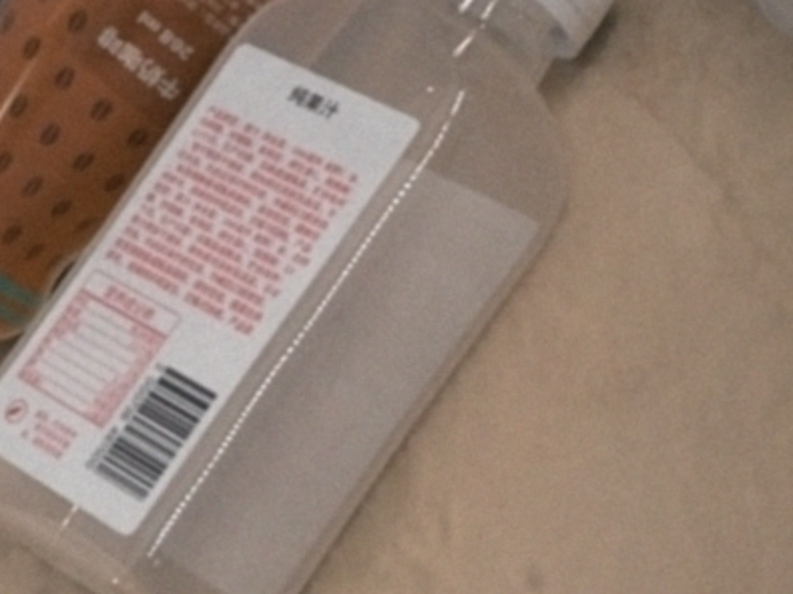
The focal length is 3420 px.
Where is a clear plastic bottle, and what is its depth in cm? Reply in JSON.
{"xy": [155, 402], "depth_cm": 61.6}
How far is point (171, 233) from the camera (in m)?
0.634
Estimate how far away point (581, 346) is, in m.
0.620
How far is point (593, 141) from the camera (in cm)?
64.1
